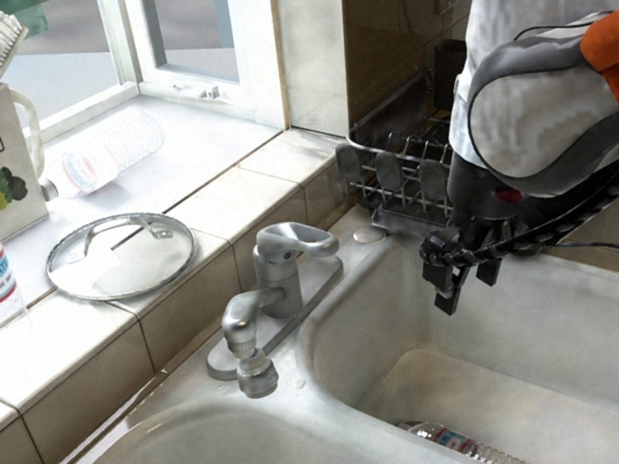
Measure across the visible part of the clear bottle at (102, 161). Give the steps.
Physical span ≈ 6.0 cm
Edges: (89, 138), (112, 179)
Span in the image = sqrt((112 - 89)^2 + (179 - 138)^2) = 47 px
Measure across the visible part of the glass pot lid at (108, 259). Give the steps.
Physical span ≈ 16.8 cm
Edges: (47, 275), (196, 238)
Span in the image = sqrt((196 - 47)^2 + (275 - 238)^2) = 154 px
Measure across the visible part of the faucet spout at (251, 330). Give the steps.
Physical span ≈ 9.7 cm
Edges: (246, 396), (255, 290)
Span in the image = sqrt((255 - 246)^2 + (396 - 290)^2) = 106 px
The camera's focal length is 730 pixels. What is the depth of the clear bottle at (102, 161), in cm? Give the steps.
Depth = focal length * physical span / span in the image = 730 * 6.0 / 47 = 93.2 cm
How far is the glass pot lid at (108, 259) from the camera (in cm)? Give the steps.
Depth = focal length * physical span / span in the image = 730 * 16.8 / 154 = 79.6 cm
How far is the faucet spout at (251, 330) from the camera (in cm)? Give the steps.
Depth = focal length * physical span / span in the image = 730 * 9.7 / 106 = 66.8 cm
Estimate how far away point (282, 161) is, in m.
1.035
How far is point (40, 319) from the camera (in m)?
0.772
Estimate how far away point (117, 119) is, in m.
1.167
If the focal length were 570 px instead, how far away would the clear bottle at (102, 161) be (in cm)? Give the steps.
Depth = focal length * physical span / span in the image = 570 * 6.0 / 47 = 72.8 cm
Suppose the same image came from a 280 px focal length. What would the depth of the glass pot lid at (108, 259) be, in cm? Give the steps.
Depth = focal length * physical span / span in the image = 280 * 16.8 / 154 = 30.5 cm
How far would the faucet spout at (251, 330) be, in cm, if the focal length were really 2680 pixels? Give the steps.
Depth = focal length * physical span / span in the image = 2680 * 9.7 / 106 = 245.2 cm
